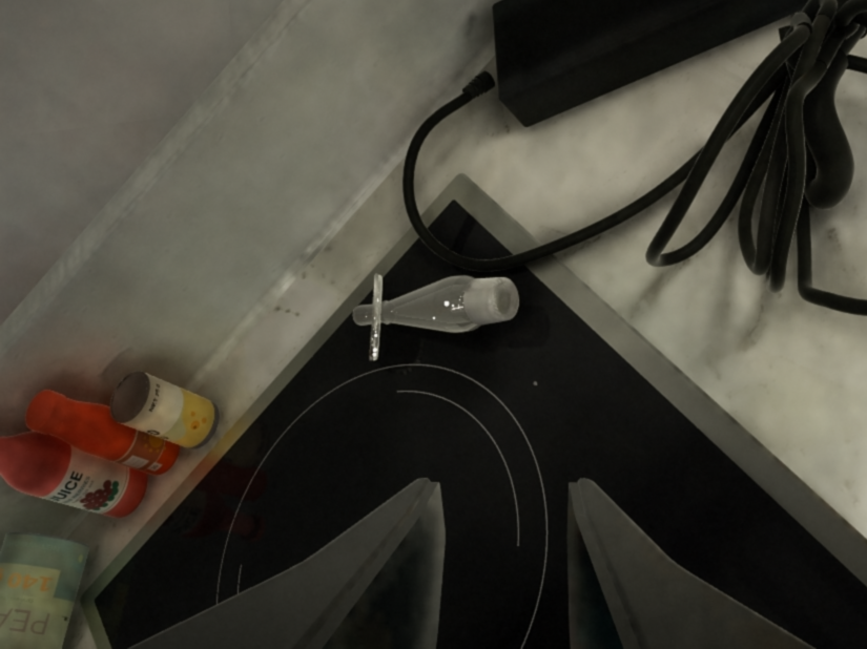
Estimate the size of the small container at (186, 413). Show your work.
Real span ≈ 5.4 cm
Edges: (114, 391), (216, 428)
Apparent span = √((216 - 114)² + (428 - 391)²) = 109 px
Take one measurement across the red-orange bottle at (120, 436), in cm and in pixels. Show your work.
Real span ≈ 7.9 cm
Edges: (28, 406), (178, 456)
Apparent span = √((178 - 28)² + (456 - 406)²) = 158 px
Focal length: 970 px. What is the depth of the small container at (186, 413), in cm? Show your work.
Depth = focal length × real span / apparent span = 970 × 5.4 / 109 = 48.1 cm
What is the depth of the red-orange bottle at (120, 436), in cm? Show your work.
Depth = focal length × real span / apparent span = 970 × 7.9 / 158 = 48.5 cm
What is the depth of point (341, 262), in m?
0.52
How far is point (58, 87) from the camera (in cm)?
43.1
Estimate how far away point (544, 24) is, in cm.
47.4
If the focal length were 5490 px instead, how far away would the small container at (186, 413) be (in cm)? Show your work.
Depth = focal length × real span / apparent span = 5490 × 5.4 / 109 = 272.0 cm
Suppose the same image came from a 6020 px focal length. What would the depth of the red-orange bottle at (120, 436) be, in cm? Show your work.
Depth = focal length × real span / apparent span = 6020 × 7.9 / 158 = 301.0 cm
